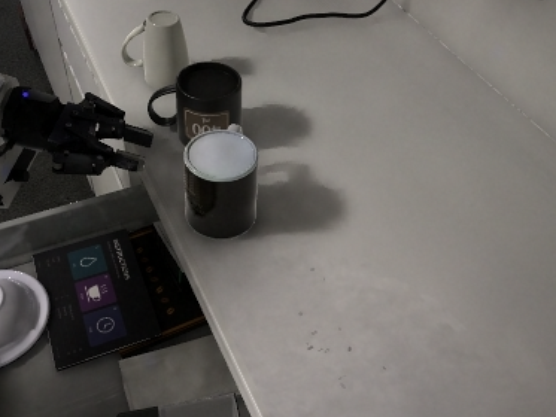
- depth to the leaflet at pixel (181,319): 0.85 m
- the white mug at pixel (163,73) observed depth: 0.87 m
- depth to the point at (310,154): 0.82 m
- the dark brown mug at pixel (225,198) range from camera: 0.65 m
